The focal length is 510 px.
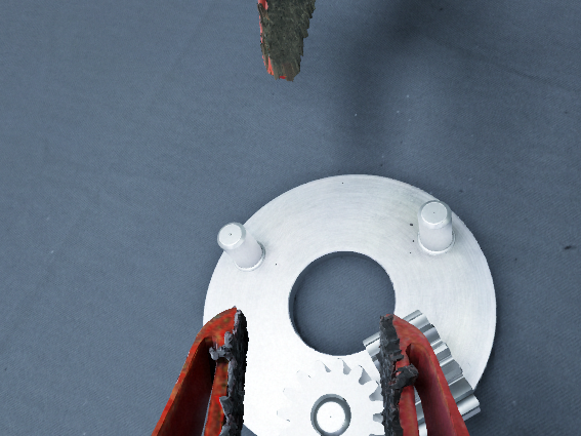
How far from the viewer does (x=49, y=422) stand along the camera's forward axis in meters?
0.258

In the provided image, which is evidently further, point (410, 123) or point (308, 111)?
point (308, 111)

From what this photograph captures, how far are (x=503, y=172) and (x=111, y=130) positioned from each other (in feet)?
0.805

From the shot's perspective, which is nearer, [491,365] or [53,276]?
[491,365]

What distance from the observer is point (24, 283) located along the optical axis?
30.4cm

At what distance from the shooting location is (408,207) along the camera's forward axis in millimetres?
247

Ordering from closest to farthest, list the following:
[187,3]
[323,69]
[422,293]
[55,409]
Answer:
1. [422,293]
2. [55,409]
3. [323,69]
4. [187,3]

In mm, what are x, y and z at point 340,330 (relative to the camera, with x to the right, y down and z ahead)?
(24, 53, 237)

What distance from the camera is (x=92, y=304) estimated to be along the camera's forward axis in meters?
0.284

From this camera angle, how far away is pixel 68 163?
340 millimetres

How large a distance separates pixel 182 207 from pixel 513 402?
0.197m

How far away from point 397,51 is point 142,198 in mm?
176

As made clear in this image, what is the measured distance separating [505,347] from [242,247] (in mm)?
124

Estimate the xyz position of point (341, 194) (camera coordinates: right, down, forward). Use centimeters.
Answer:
(2.7, -1.2, 26.2)

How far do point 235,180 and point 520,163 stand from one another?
0.154 m

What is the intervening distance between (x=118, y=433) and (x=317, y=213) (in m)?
0.141

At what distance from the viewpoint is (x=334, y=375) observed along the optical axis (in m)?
0.194

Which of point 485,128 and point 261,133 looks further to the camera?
point 261,133

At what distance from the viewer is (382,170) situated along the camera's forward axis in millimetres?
271

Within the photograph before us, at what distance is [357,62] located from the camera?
0.311 m

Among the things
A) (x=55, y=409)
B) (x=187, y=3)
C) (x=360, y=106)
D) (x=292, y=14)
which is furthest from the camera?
(x=187, y=3)

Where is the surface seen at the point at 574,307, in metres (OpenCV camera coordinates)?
(0.122, 0.038, 0.212)

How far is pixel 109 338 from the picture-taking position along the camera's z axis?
27.1 cm
